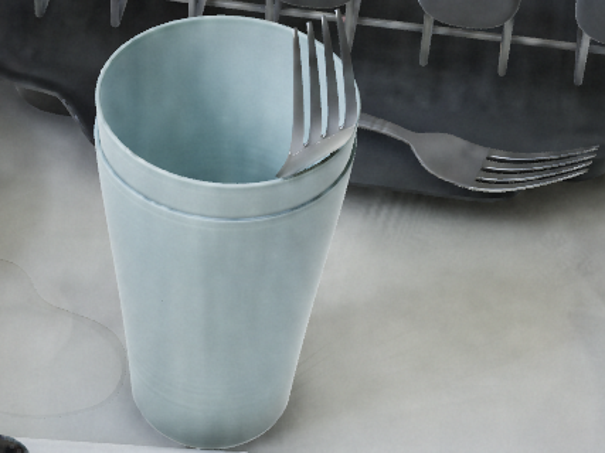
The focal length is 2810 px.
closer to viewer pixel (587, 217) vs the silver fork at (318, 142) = the silver fork at (318, 142)
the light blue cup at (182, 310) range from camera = 94.9 centimetres
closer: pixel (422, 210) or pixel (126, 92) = pixel (126, 92)
